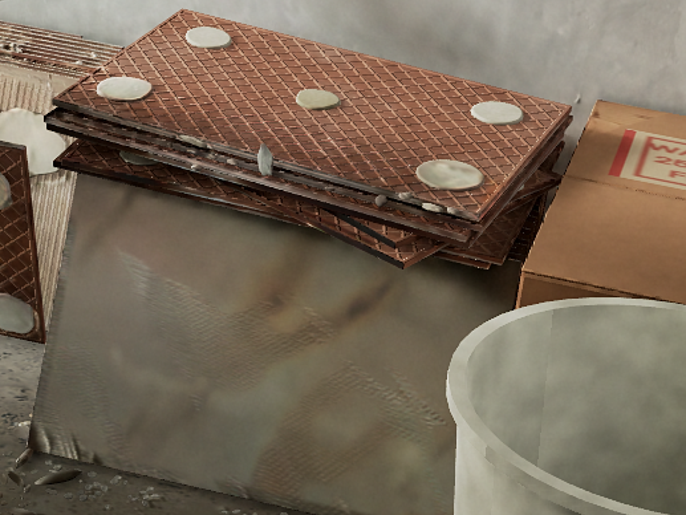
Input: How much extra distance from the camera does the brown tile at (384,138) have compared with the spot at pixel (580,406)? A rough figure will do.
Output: 25cm
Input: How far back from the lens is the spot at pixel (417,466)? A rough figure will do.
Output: 175cm
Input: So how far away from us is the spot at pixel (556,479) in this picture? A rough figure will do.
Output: 126cm
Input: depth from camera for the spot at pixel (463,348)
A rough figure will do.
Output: 141cm
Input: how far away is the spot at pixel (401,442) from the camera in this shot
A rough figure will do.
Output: 175cm
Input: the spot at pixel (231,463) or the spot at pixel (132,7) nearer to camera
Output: The spot at pixel (231,463)
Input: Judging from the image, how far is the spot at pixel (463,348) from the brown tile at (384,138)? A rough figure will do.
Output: 40cm
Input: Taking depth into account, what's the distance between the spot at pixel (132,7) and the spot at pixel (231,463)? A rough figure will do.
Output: 52cm
